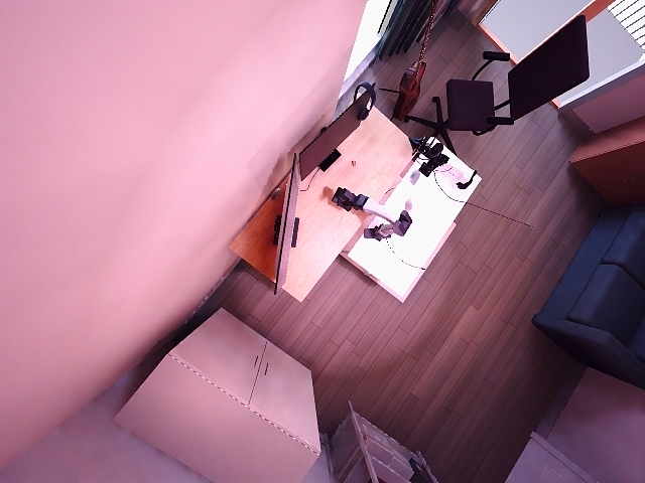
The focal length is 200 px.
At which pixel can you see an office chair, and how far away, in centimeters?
(538, 83), 155.0 centimeters

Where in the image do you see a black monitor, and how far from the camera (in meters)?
(314,152), 1.054 meters

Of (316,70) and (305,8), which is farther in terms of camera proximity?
(316,70)

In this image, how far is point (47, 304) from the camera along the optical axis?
0.442 metres

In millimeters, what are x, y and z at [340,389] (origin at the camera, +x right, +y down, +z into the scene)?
(186, 1564, 2117)

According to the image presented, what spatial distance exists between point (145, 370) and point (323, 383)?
5.036 ft

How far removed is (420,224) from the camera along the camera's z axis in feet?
4.823

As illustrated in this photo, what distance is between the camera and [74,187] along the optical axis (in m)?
0.330

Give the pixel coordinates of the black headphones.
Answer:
[363,111]

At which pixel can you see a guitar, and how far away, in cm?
(408, 101), 204.1 cm

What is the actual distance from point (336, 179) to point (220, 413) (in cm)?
159.3

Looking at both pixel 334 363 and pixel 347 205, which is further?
pixel 334 363

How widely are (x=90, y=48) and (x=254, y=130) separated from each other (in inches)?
17.62

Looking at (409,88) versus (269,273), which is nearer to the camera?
(269,273)

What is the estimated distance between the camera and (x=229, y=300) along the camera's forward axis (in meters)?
1.982

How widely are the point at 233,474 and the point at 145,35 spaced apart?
6.177 feet

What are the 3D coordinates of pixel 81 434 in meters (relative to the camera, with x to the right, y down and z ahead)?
(-1.187, 0.949, 0.990)

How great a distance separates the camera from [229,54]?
40.4 centimetres

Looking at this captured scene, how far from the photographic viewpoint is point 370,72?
2219 millimetres

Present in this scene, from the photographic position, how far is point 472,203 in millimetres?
2364

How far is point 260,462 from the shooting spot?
118.8 cm
